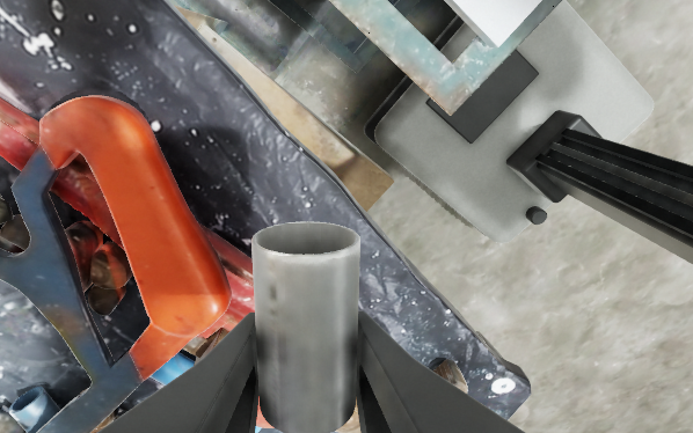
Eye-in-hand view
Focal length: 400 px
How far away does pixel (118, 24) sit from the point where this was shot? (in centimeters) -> 17.7
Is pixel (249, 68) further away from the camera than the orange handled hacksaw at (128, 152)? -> Yes
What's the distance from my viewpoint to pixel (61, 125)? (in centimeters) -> 16.1
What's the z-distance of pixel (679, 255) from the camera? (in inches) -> 25.5
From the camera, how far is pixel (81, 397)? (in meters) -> 0.218
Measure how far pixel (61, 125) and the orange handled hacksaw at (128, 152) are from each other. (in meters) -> 0.030
